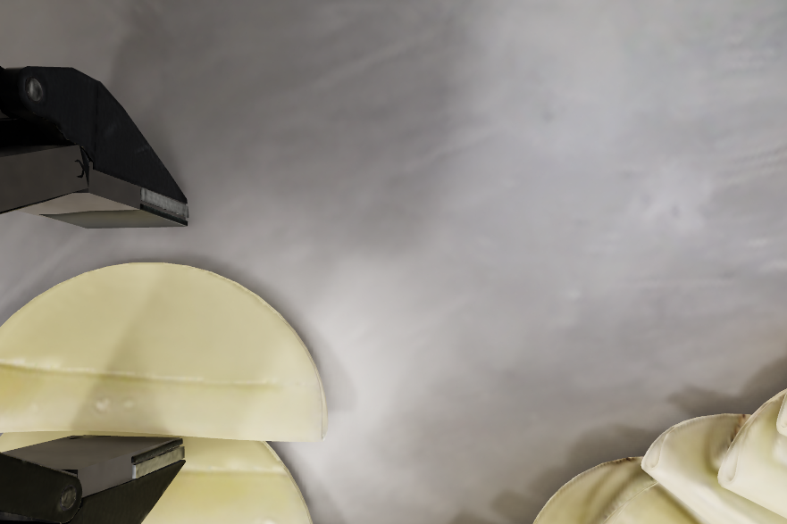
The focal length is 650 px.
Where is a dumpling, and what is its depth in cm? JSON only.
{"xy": [122, 339], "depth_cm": 15.1}
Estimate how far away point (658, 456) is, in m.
0.133
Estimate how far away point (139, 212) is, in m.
0.141
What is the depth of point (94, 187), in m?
0.122
